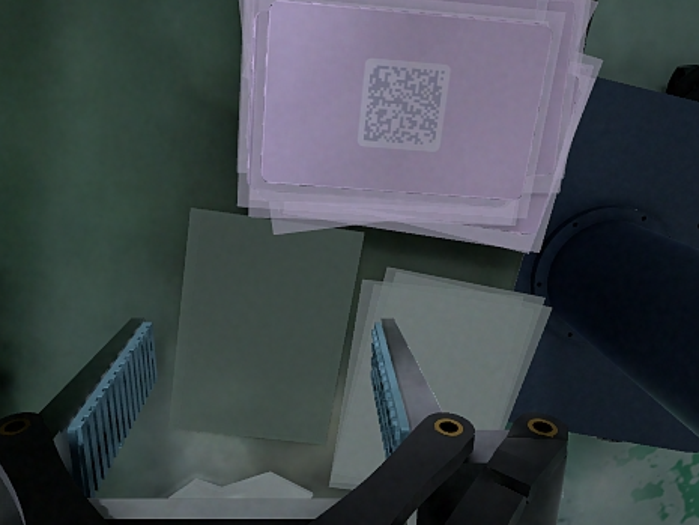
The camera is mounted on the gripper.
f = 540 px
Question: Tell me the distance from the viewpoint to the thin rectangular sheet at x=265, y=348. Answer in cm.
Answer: 20.9 cm.

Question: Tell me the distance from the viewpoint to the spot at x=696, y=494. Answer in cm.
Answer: 125.2 cm.

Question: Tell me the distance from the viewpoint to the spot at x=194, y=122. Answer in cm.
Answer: 18.2 cm.

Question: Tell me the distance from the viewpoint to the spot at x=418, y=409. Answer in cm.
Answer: 13.6 cm.

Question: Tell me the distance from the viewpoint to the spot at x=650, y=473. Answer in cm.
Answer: 122.2 cm.

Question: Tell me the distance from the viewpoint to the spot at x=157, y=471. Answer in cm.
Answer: 22.4 cm.

